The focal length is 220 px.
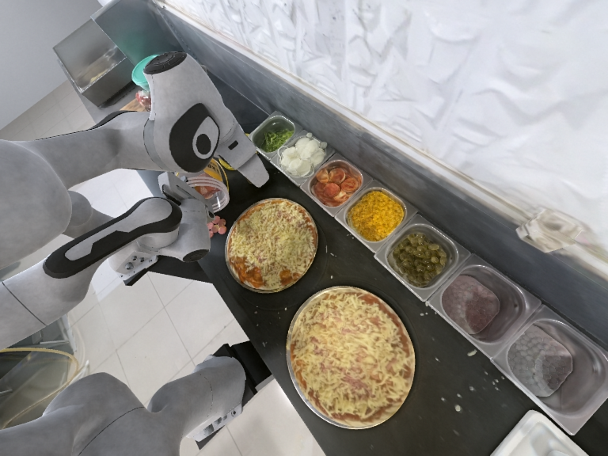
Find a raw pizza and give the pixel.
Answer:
(370, 373)

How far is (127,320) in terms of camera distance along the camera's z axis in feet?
5.88

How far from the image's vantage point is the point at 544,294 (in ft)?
1.63

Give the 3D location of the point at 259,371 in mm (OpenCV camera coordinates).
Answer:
(-145, 466, 723)

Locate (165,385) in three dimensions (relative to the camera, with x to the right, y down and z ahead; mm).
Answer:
(-301, 342, 486)

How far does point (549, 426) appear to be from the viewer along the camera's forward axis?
19.14 inches

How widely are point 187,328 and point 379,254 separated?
1.66 m

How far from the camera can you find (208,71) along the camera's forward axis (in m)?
1.26

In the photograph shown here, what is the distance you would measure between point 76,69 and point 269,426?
2.56 metres

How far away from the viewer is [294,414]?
1.34 metres

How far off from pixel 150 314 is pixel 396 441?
1.90 metres

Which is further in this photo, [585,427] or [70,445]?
[585,427]

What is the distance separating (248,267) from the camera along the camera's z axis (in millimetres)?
779

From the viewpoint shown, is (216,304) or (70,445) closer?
(70,445)

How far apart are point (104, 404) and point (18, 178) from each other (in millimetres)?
370

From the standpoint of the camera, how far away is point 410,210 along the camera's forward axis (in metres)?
0.63

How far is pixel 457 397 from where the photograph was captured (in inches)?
21.71

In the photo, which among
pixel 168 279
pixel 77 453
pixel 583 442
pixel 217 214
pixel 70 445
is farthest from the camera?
pixel 168 279
